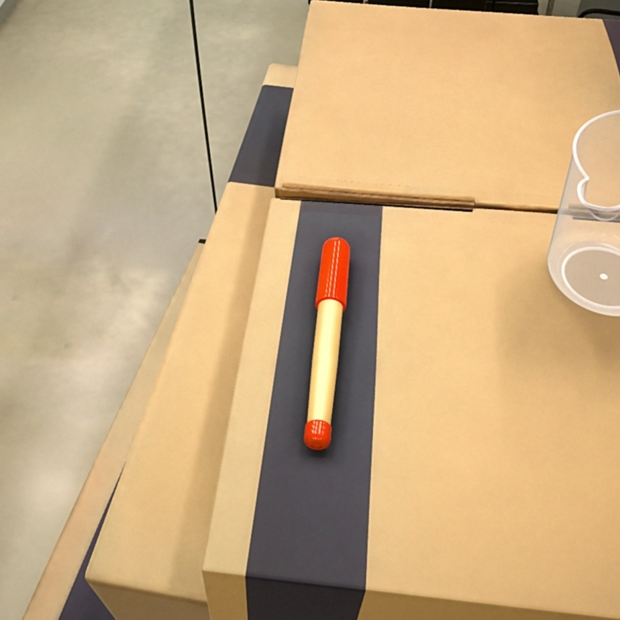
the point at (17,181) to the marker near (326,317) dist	134.9 cm.
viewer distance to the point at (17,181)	152.7 cm.
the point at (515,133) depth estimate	50.0 cm.
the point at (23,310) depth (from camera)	130.8 cm.
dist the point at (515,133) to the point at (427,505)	29.2 cm.
